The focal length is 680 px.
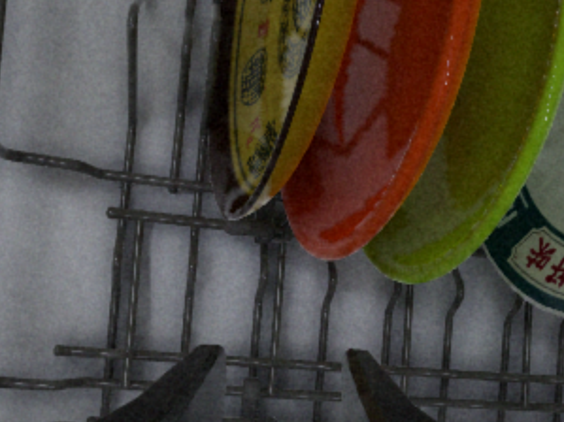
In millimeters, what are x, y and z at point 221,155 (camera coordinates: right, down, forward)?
(-23, -21, 276)

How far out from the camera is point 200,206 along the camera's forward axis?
29.0 cm

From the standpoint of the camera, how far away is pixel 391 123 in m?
0.222

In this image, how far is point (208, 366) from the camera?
0.415 ft

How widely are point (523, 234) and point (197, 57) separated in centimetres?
15.7

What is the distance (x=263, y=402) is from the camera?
0.288 m

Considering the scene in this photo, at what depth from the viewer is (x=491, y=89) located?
0.717 feet

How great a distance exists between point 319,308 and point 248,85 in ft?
0.324

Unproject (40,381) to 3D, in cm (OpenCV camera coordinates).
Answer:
(-8.8, 6.4, 25.5)

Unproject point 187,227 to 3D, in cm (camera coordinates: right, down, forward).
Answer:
(-3.9, 0.8, 29.3)

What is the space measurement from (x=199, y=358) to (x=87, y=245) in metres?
0.168

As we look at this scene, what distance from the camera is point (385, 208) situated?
0.607ft

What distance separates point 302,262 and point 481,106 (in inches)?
4.36

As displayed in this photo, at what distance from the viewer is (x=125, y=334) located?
28.4 cm

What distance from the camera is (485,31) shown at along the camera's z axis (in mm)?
227

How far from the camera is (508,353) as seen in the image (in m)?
0.301
